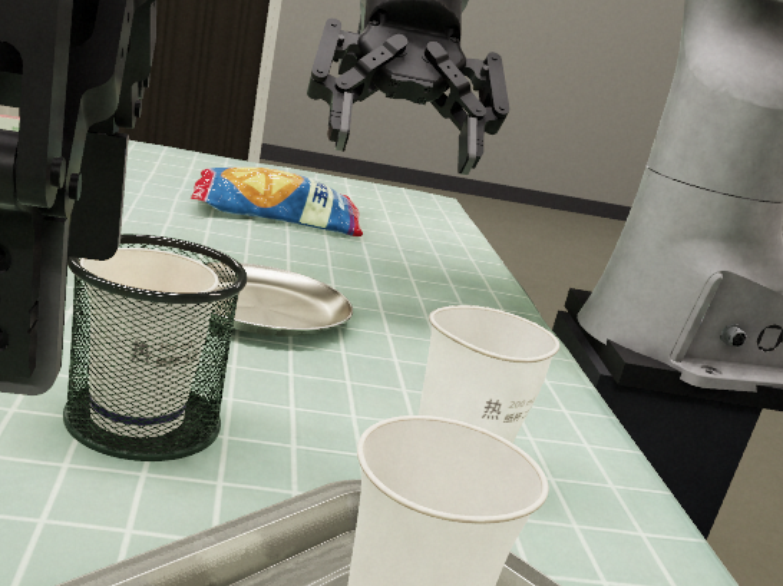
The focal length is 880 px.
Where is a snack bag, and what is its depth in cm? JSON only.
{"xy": [301, 204], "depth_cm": 89.5}
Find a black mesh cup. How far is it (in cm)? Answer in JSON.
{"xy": [187, 440], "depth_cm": 48.1}
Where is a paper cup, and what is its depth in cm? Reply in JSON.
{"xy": [456, 473], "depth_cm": 37.5}
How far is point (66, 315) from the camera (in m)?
0.60
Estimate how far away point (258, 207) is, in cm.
89.3
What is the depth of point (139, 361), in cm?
45.1
